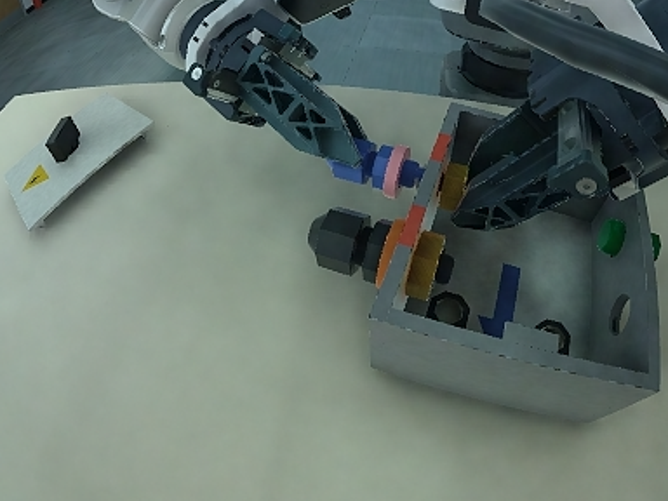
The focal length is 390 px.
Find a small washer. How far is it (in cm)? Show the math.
Location: (397, 164)
Edge pixels: (389, 198), (402, 146)
Span in pixels = sqrt((402 - 389)^2 + (198 - 146)^2) = 54 px
Real span ≈ 2.6 cm
Depth = focal length * real span / span in pixels = 390 * 2.6 / 54 = 18.8 cm
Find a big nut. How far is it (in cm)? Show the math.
Location: (420, 273)
Edge pixels: (414, 297), (433, 233)
Span in pixels = sqrt((433 - 414)^2 + (297 - 233)^2) = 67 px
Real span ≈ 2.7 cm
Depth = focal length * real span / span in pixels = 390 * 2.7 / 67 = 15.7 cm
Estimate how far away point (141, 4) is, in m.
0.186
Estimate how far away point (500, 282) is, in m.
0.193
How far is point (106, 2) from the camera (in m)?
0.187
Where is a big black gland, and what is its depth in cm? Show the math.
Location: (336, 249)
Edge pixels: (337, 272), (355, 212)
Span in pixels = sqrt((355 - 337)^2 + (272 - 212)^2) = 63 px
Real span ≈ 2.7 cm
Depth = focal length * real span / span in pixels = 390 * 2.7 / 63 = 16.7 cm
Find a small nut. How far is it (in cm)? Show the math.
Location: (453, 195)
Edge pixels: (448, 210), (458, 163)
Span in pixels = sqrt((458 - 448)^2 + (210 - 163)^2) = 48 px
Real span ≈ 2.3 cm
Depth = focal length * real span / span in pixels = 390 * 2.3 / 48 = 18.7 cm
